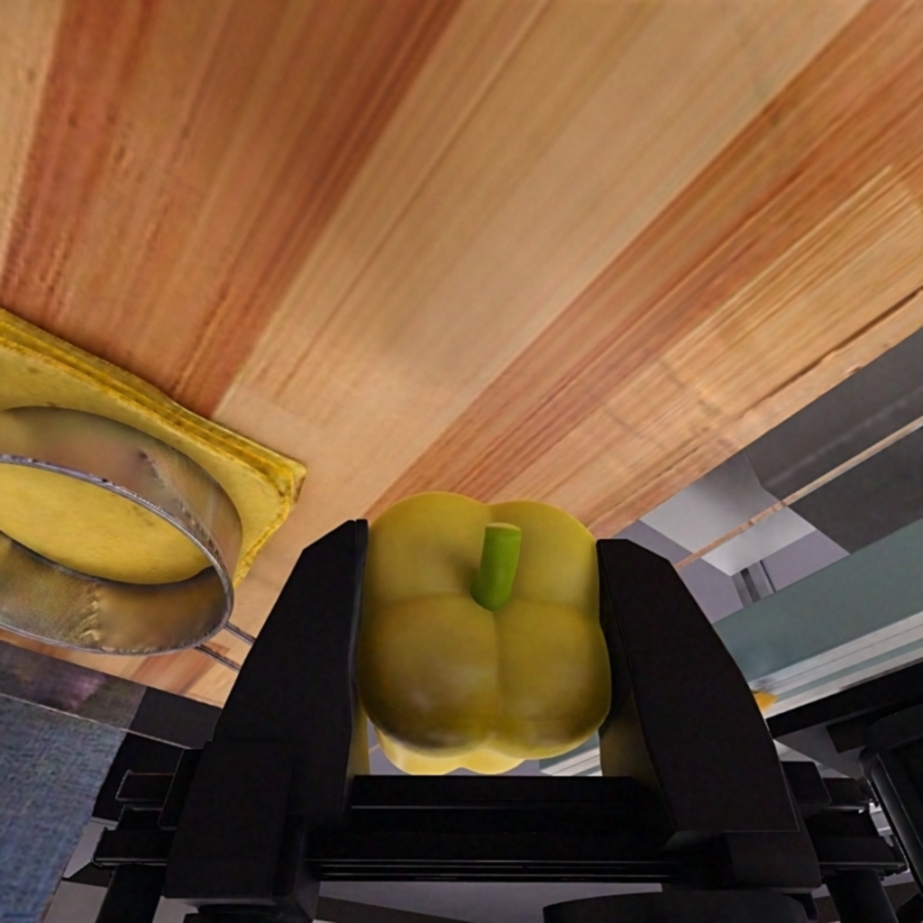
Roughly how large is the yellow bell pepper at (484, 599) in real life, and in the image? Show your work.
Physical span ≈ 5.3 cm
Opposite edges: (484, 504), (484, 773)
Span in the image = 773 - 504 = 269 px
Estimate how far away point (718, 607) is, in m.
1.17
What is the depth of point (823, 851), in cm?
7.0
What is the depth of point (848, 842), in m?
0.07
